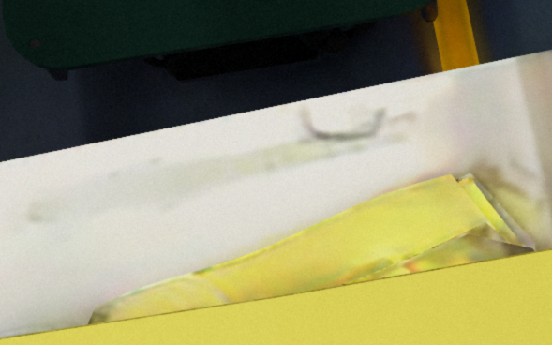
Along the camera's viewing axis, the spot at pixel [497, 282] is 0.69 m out.
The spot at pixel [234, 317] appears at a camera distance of 0.70 m.
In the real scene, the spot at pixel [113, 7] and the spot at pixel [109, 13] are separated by 0.01 m, point to point.
